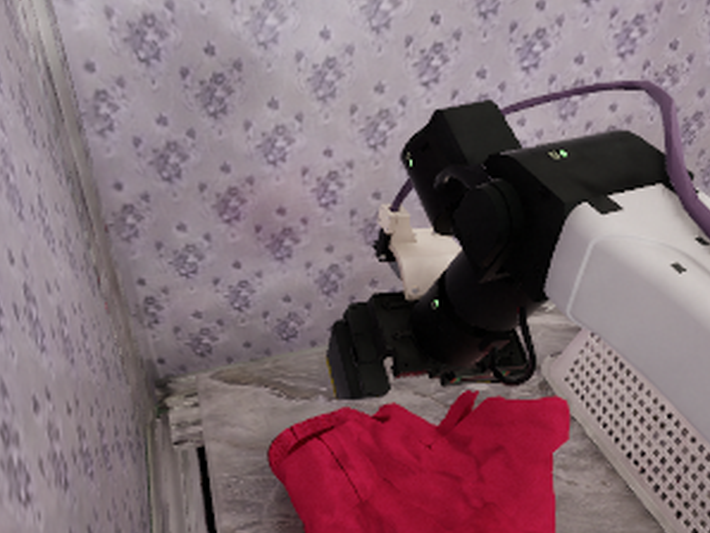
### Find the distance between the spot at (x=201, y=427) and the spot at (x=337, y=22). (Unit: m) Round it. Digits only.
0.49

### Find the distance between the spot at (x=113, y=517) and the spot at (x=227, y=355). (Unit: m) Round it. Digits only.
0.35

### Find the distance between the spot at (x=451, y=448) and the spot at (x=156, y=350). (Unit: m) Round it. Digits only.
0.40

